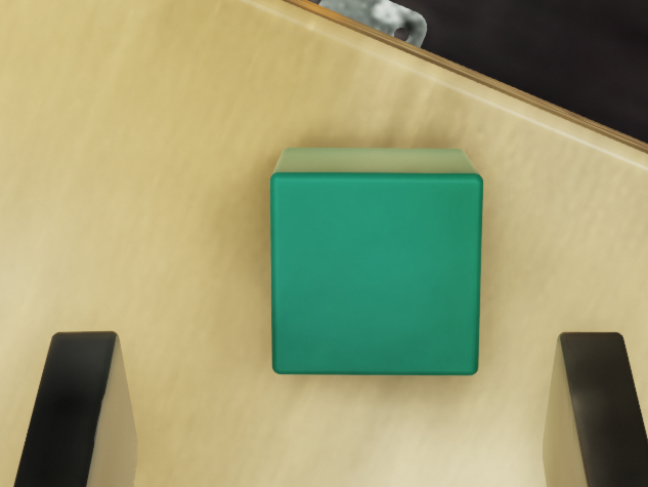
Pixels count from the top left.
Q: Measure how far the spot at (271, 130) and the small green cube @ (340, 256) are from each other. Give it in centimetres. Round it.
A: 3 centimeters
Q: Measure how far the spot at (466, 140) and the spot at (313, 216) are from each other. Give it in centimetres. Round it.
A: 3 centimeters
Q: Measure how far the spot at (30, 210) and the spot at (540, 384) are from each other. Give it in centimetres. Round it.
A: 8 centimeters
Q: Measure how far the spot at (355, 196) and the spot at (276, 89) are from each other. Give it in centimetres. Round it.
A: 3 centimeters
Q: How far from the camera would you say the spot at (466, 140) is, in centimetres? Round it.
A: 17 centimeters
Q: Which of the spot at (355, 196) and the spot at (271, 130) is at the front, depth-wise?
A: The spot at (355, 196)
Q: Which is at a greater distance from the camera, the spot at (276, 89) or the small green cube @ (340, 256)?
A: The spot at (276, 89)
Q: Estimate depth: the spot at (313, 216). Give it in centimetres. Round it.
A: 15 centimeters
